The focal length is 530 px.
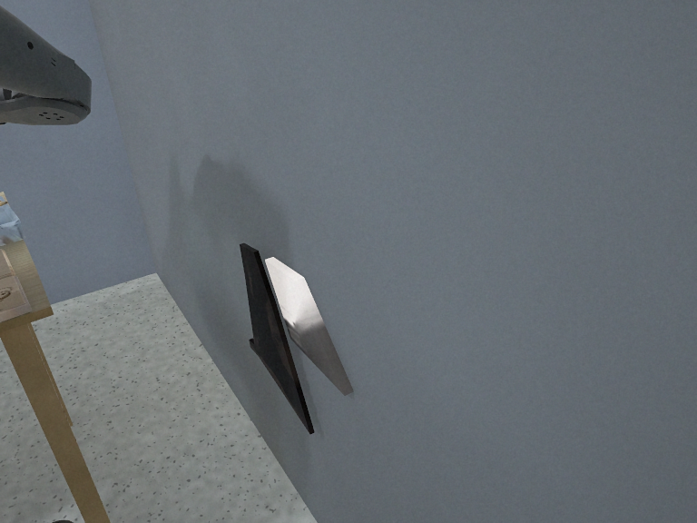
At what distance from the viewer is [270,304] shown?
1.096m

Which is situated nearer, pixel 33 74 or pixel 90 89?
pixel 33 74

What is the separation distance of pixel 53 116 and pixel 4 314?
354 mm

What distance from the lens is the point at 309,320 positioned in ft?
3.223

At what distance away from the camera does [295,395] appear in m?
1.140

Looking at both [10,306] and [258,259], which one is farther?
[258,259]

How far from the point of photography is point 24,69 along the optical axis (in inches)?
29.50

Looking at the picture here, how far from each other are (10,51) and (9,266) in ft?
1.629

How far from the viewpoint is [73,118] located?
0.910 meters

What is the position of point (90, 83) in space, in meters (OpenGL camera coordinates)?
(-0.449, 0.308, -0.915)

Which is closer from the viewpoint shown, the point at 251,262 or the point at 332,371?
the point at 332,371

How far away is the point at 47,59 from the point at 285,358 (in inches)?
26.93

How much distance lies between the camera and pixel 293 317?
1.049m

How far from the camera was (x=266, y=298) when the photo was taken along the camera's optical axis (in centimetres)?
110.9

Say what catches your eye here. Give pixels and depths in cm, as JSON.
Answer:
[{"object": "shiny flat panel", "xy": [301, 317], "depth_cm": 101.0}]

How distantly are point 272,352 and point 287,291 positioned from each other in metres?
0.219

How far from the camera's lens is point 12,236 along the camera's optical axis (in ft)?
3.846

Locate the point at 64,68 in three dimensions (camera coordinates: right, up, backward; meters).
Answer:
(-0.447, 0.304, -0.830)
